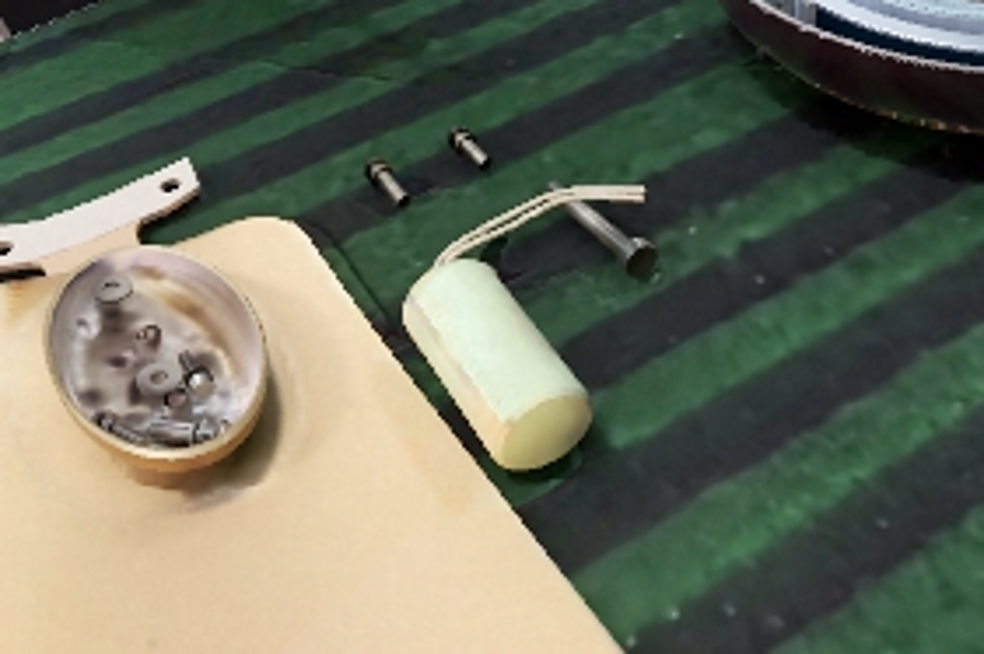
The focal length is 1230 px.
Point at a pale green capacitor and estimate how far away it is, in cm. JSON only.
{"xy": [527, 403], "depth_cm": 28.4}
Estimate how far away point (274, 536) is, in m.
0.288
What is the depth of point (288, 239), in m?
0.371
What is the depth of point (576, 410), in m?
0.292
